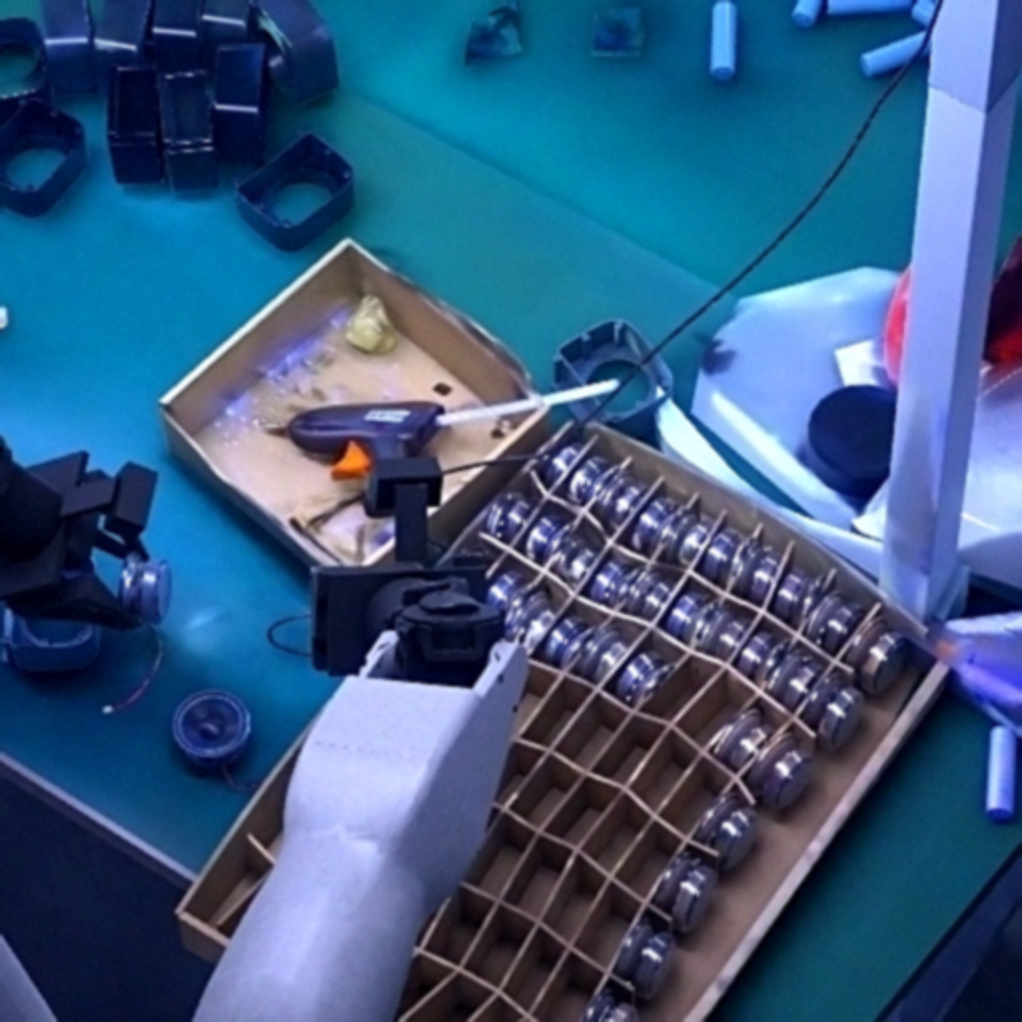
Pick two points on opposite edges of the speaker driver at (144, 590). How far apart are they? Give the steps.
True size ≈ 4.7 cm
Edge pixels: (140, 626), (148, 561)
Size in pixels = √((148 − 140)² + (626 − 561)²) = 65 px
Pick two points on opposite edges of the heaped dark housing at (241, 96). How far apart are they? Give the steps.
True size ≈ 9.0 cm
Edge pixels: (241, 43), (241, 163)
Size in pixels = 163 − 43 = 120 px
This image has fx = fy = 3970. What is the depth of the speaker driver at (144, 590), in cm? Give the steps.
Distance from the camera = focal length × true size / size in pixels = 3970 × 4.7 / 65 = 287.1 cm
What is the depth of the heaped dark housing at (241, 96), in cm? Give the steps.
Distance from the camera = focal length × true size / size in pixels = 3970 × 9.0 / 120 = 297.8 cm
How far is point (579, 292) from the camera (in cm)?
294.9
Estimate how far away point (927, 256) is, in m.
2.415
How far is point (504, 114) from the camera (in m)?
3.039
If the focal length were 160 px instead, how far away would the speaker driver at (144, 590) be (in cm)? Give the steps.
Distance from the camera = focal length × true size / size in pixels = 160 × 4.7 / 65 = 11.6 cm
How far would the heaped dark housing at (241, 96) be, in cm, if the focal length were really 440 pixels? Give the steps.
Distance from the camera = focal length × true size / size in pixels = 440 × 9.0 / 120 = 33.0 cm
